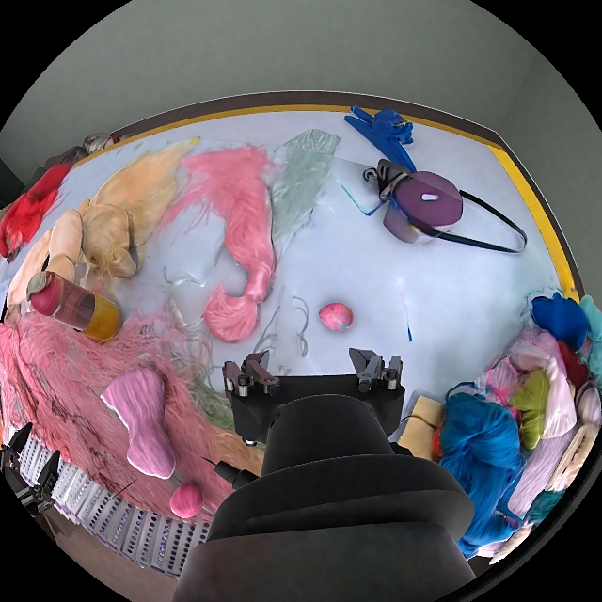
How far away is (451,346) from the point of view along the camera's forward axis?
13.47 inches

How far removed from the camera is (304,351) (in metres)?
0.34

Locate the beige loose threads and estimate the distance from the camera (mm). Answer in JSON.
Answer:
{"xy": [143, 183], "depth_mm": 456}

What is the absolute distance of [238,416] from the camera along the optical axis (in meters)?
0.11

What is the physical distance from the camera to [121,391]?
269mm

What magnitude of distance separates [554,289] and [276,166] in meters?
0.80

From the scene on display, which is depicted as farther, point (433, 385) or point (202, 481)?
point (433, 385)

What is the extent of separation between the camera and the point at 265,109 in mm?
592

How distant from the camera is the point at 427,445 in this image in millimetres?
277

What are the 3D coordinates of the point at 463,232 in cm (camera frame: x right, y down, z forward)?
(35.6, -15.0, 42.3)

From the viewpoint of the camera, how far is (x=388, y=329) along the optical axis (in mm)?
355

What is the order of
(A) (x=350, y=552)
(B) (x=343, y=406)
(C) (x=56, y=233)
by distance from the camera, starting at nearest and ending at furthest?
(A) (x=350, y=552) → (B) (x=343, y=406) → (C) (x=56, y=233)

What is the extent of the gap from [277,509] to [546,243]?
0.88 m

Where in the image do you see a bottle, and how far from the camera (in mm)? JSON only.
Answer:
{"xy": [75, 300], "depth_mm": 247}

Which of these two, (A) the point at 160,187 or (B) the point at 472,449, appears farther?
(A) the point at 160,187

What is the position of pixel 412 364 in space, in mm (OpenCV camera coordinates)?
(174, 99, 335)

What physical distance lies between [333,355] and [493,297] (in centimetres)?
35.3

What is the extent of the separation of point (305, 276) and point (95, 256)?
0.42m

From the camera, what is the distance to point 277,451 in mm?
63
